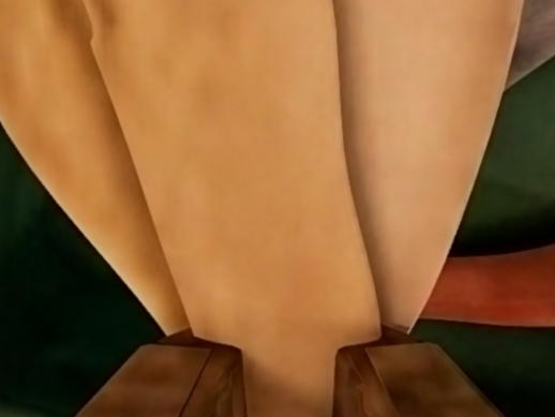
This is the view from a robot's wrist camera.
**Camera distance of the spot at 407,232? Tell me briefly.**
Approximately 0.117 m.

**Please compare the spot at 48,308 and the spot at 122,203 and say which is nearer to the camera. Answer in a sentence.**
That's the spot at 122,203.

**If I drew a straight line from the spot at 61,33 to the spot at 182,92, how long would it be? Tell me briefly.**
Close to 0.026 m.

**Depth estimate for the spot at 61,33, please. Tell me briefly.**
Roughly 0.115 m.

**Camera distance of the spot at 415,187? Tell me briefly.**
Somewhere near 0.114 m.

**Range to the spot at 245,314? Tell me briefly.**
Maybe 0.114 m.

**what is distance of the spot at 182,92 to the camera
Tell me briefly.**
Around 0.100 m.

